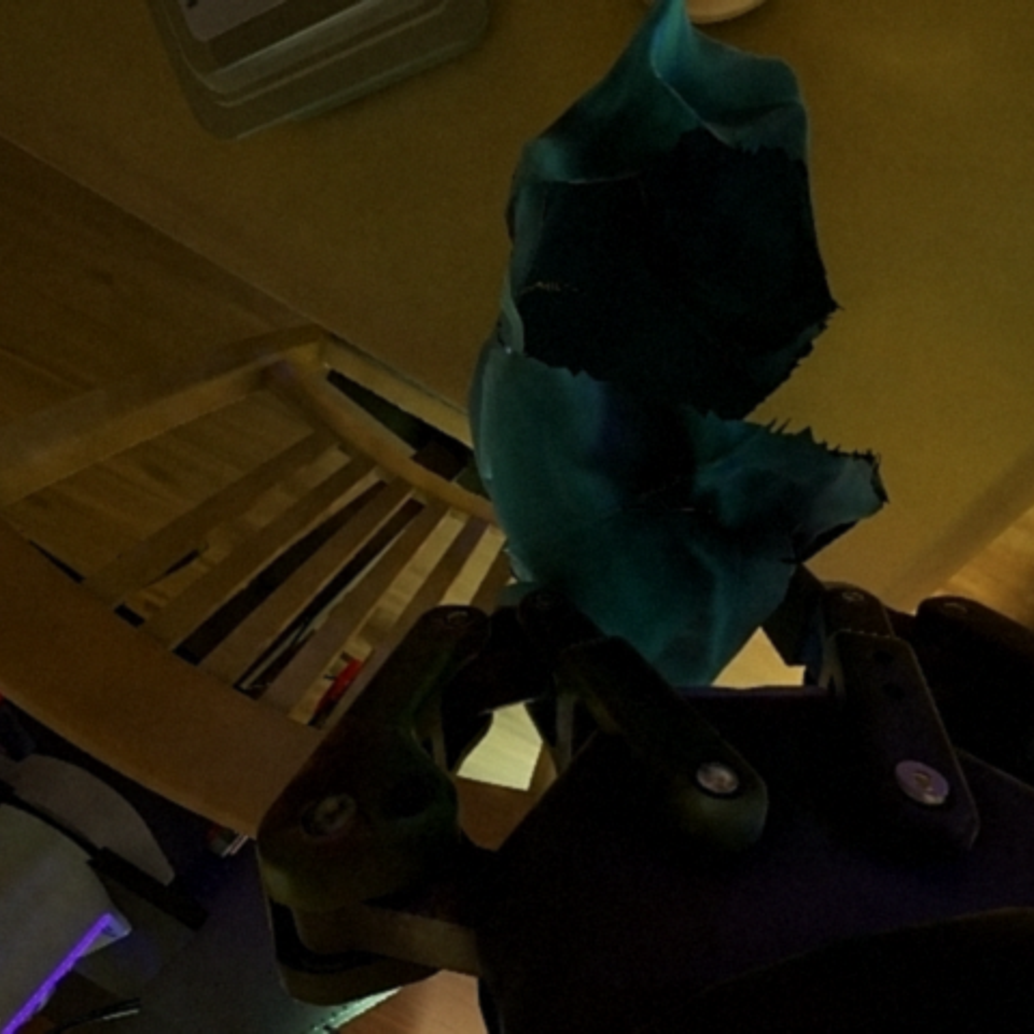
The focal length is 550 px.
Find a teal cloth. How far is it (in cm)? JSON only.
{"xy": [666, 362], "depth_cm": 21.9}
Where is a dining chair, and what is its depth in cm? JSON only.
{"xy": [205, 752], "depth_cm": 31.8}
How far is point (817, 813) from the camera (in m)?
0.070
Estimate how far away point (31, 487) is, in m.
0.376
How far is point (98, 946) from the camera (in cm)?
45.9
